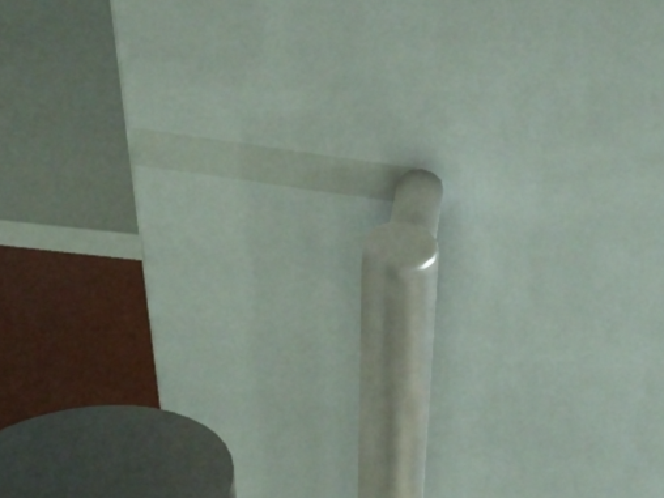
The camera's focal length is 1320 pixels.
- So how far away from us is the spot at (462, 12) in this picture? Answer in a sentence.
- In camera coordinates, the spot at (462, 12) has a depth of 17.6 centimetres.
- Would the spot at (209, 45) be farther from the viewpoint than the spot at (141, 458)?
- Yes
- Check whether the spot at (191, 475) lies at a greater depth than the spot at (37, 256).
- No
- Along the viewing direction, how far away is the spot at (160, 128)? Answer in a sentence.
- The camera sees the spot at (160, 128) at a depth of 19.8 centimetres.
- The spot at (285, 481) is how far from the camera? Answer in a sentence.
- The distance between the lens and the spot at (285, 481) is 24.8 centimetres.
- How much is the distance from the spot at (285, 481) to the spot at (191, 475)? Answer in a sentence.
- Taking depth into account, the spot at (285, 481) and the spot at (191, 475) are 15.8 centimetres apart.
